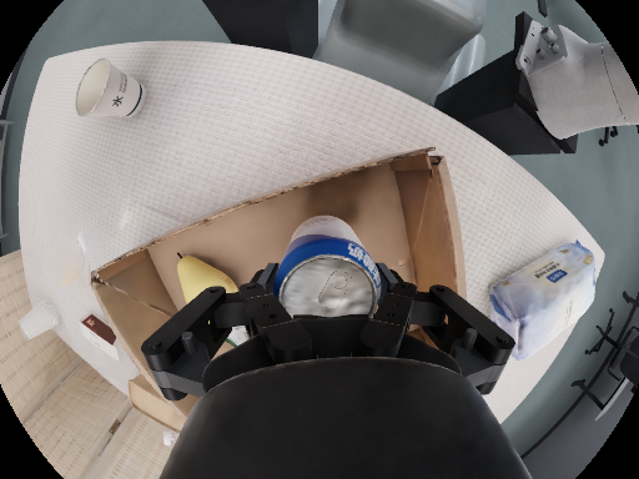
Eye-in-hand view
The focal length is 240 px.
Q1. For this photo, is the spot at (351,257) or the spot at (346,338) closer to the camera?
A1. the spot at (346,338)

Q2. How far is the spot at (434,287) from me, looking through this camera? Roughly is fine.
A2. 11 centimetres

Q3. Estimate how far from the lens the white paper cup located at (102,79) is. Roughly is fine.
A3. 17 centimetres

Q4. How far into the scene is the spot at (395,273), counting from the camera? Roughly is fine.
A4. 15 centimetres

Q5. Is it more than 9 centimetres from the camera to the spot at (432,195)?
A5. yes

